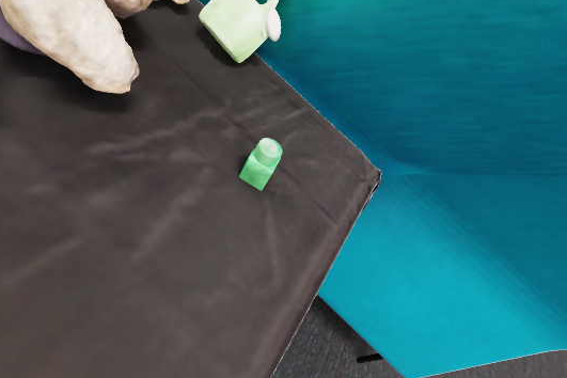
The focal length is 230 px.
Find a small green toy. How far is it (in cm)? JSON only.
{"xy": [256, 163], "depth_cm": 23.6}
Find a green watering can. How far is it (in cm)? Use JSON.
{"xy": [226, 12], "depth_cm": 32.2}
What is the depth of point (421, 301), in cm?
52.5
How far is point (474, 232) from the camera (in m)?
0.406
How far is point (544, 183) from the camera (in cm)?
29.6
